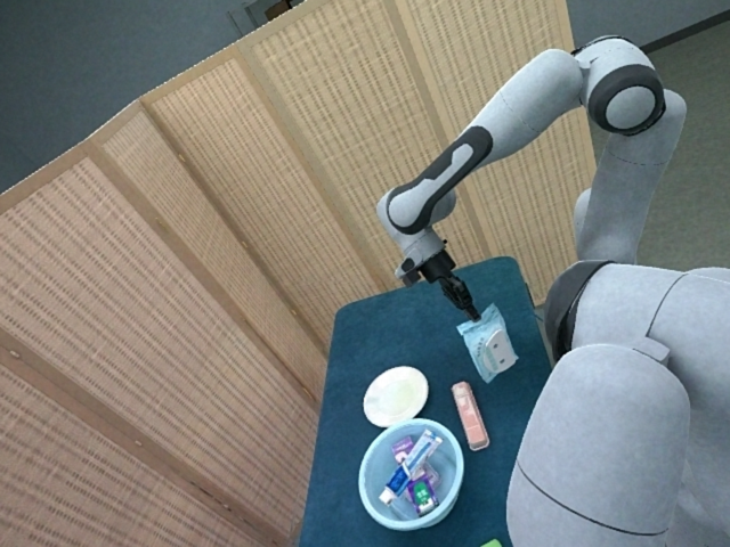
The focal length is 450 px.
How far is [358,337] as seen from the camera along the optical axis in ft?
5.23

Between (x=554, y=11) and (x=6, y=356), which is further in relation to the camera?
(x=554, y=11)

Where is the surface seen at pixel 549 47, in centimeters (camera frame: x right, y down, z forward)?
(63.3, -77.8, 154.2)

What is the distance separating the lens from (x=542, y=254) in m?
2.07

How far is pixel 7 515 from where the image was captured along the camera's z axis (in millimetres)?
1089

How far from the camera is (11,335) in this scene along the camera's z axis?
3.799 feet

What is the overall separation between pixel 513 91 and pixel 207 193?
1.45m

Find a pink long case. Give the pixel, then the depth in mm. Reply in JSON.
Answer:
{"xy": [472, 432], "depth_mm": 1107}

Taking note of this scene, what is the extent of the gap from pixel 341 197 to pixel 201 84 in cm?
65.6

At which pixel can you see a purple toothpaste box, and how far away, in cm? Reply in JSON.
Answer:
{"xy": [424, 498], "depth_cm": 98.7}

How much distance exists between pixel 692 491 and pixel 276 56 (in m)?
1.57

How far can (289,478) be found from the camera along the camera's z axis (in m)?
1.86

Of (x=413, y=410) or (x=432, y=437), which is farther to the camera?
(x=413, y=410)

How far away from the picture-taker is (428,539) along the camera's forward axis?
991mm

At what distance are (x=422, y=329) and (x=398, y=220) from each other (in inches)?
26.33

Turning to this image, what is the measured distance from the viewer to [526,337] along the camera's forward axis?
1.27m

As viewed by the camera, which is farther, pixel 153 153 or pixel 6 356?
pixel 153 153

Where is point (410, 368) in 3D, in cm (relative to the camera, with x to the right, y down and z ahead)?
(13.6, 28.7, 135.4)

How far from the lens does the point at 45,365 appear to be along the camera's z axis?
1.21 meters

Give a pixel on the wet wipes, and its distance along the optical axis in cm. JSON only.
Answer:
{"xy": [483, 342], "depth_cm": 99.0}

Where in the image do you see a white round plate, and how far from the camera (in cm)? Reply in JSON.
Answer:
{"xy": [387, 396], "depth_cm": 133.5}
